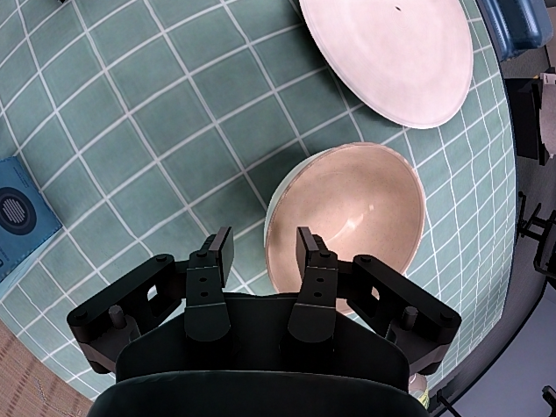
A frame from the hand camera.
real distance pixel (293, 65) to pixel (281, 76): 1.3 cm.
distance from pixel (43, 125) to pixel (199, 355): 19.2 cm.
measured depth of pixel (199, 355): 5.5 cm.
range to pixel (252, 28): 14.9 cm.
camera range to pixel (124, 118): 14.4 cm.
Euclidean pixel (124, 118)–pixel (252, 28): 10.8 cm.
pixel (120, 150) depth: 14.8 cm.
